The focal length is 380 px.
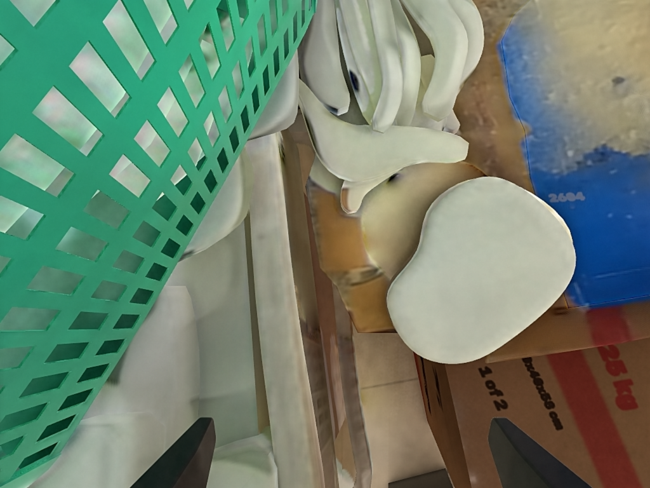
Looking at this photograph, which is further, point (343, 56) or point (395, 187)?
point (343, 56)

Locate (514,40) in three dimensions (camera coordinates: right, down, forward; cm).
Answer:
(18.2, -19.4, 36.0)

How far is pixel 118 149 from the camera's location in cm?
11.6

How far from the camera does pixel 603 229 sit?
31.2cm

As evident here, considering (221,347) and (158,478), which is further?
(221,347)

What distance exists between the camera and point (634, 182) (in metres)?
0.316

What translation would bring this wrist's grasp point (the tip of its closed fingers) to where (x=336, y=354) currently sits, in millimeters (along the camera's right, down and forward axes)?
(17, 195, 745)

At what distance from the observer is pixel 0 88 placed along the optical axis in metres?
0.074

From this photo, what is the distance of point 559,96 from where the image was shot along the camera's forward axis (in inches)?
13.44

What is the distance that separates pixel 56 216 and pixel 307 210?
707mm

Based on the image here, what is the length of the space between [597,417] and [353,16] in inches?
17.81

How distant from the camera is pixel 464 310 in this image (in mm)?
287

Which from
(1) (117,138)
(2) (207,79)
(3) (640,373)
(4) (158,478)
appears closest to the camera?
(4) (158,478)

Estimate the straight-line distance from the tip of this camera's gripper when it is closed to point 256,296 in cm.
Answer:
16.3

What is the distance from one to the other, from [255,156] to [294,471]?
22.7cm

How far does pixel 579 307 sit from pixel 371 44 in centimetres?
29.4

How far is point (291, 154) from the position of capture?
584 millimetres

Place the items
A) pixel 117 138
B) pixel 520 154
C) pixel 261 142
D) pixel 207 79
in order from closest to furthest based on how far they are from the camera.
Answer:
pixel 117 138
pixel 207 79
pixel 261 142
pixel 520 154

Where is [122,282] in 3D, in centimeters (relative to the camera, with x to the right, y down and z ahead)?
(-8.7, 1.6, 16.0)

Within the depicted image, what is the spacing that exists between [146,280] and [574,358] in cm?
39.9

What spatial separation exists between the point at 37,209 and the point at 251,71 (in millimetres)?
178

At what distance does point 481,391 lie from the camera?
383mm

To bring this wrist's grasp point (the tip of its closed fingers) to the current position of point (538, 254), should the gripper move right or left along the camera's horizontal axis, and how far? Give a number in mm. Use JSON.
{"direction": "right", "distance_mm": 155}

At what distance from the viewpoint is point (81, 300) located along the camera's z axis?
13.8 centimetres

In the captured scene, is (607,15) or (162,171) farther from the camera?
(607,15)

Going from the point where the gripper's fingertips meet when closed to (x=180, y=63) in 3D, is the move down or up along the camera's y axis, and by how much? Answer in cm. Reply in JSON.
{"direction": "up", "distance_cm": 11.9}

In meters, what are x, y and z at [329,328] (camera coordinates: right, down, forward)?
(0.011, 0.187, 0.837)
